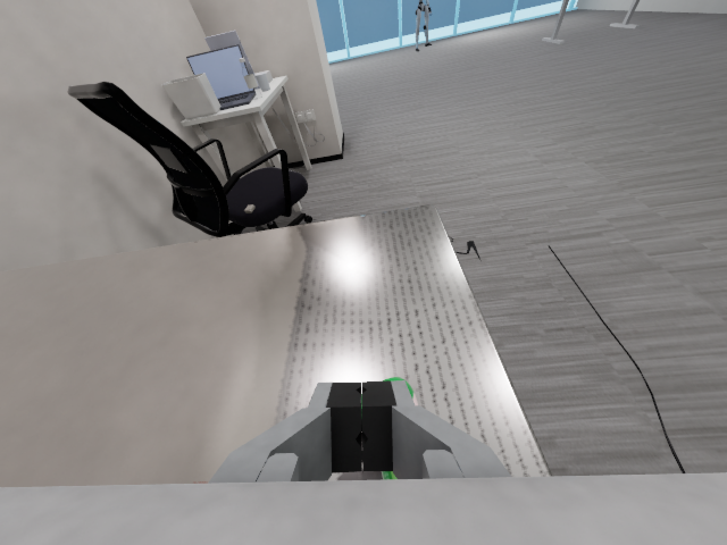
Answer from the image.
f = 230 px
> Estimate how far from the lens the desk at (x=256, y=110) is. Reply in plain English.
That's 133.6 cm.
> I'd like to know which is nearer the camera: the point at (x=49, y=64) or the point at (x=126, y=281). Reply in plain English.
The point at (x=126, y=281) is closer to the camera.
> Please give distance of the chair at (x=105, y=100) from the desk at (x=256, y=110). Reply in plain English.
76.2 cm or so.
> How much farther than the chair at (x=105, y=100) is the point at (x=75, y=169) from the camera? Reply in plain English.
By about 15.6 cm.
> Quick one: depth of the point at (x=370, y=221)? Reply in plain English.
About 38.3 cm from the camera.
> How far does the point at (x=404, y=282) lie from the point of view of this shot? Reply in plain English.
29.4 cm, roughly.
> Estimate the real-world distance between the point at (x=126, y=281) and the point at (x=75, y=169). Reply in plain English.
Somewhere around 94.2 cm.
> Roughly how far is the point at (x=49, y=64) from the point at (x=370, y=221) in the actual scene? Reply in plain English.
I get 141.1 cm.
